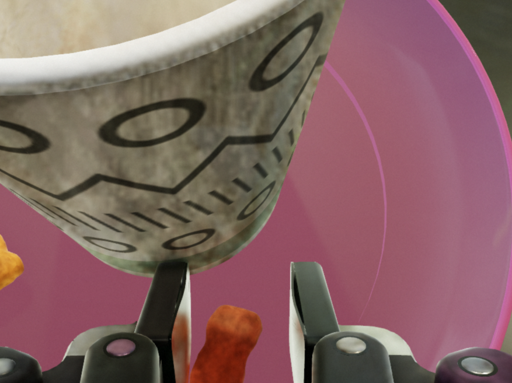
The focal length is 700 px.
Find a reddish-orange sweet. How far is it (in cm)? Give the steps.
Location: (219, 366)
Endpoints: (203, 345), (246, 360)
Size in the image = √((246 − 203)² + (360 − 345)²) = 46 px
True size ≈ 1.0 cm
Distance from the camera = focal length × true size / size in the image = 700 × 1.0 / 46 = 15.2 cm
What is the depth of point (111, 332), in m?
0.127
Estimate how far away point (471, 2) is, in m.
0.211
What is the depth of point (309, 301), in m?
0.134
